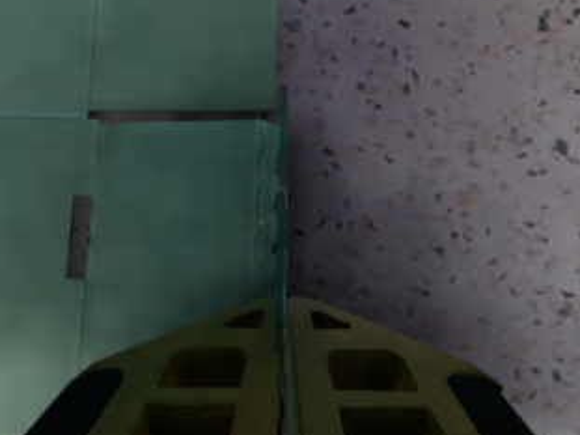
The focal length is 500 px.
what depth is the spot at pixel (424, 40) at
about 11.9 cm
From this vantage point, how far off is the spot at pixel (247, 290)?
about 10.9 cm
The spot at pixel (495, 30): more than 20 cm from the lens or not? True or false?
false
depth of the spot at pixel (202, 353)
about 7.5 cm
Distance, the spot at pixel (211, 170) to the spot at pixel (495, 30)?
about 7.8 cm
